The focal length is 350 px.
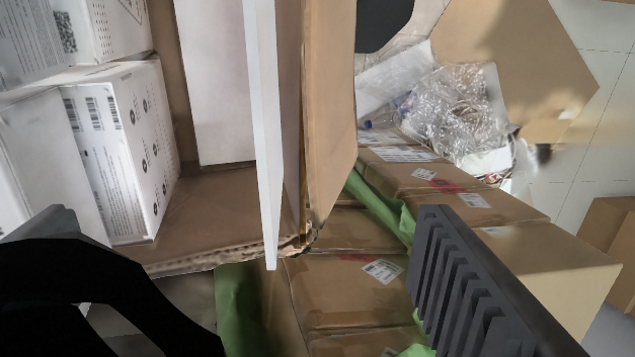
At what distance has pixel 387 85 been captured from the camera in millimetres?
1341

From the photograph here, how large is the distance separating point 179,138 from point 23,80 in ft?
0.803

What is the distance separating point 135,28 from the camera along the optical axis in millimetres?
294

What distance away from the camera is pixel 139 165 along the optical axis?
0.259 meters

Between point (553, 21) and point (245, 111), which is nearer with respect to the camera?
point (245, 111)

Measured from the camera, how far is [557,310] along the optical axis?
0.682 meters

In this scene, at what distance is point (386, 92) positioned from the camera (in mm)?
1351

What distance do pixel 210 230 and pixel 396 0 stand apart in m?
1.152

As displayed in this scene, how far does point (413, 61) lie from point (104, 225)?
4.187 ft

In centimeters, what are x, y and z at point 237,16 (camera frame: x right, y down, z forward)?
(-8.1, -16.2, 35.6)

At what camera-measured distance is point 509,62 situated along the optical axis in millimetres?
1459

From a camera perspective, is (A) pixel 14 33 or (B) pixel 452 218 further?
(A) pixel 14 33

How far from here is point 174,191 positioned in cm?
38.4

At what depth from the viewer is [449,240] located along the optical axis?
70 millimetres

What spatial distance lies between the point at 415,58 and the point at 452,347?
1.389 m

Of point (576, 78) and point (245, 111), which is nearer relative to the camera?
point (245, 111)

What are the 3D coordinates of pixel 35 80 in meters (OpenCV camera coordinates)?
(-0.135, -0.047, 0.162)

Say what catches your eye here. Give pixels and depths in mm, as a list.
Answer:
- clear plastic wrap [430, 114]: 1288 mm
